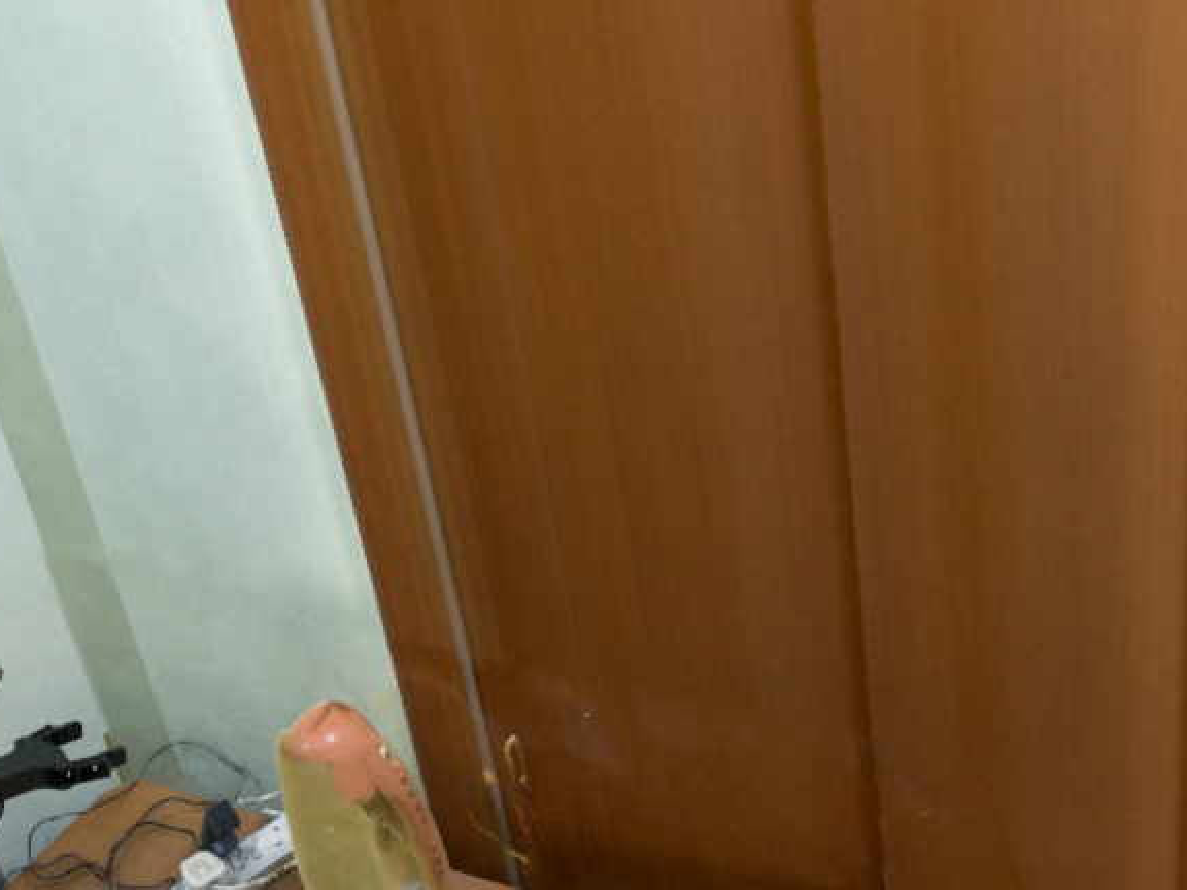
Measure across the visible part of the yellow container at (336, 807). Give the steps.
Actual size ≈ 13.4 cm
Edges: (286, 820), (417, 787)
Apparent size = √((417 − 286)² + (820 − 787)²) = 135 px
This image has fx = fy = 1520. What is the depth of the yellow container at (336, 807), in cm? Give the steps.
Depth = focal length × actual size / apparent size = 1520 × 13.4 / 135 = 150.9 cm
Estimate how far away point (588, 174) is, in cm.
115.9
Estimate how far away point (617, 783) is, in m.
1.47
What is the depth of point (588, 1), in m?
1.09
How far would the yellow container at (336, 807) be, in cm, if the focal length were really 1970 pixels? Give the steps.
Depth = focal length × actual size / apparent size = 1970 × 13.4 / 135 = 195.5 cm
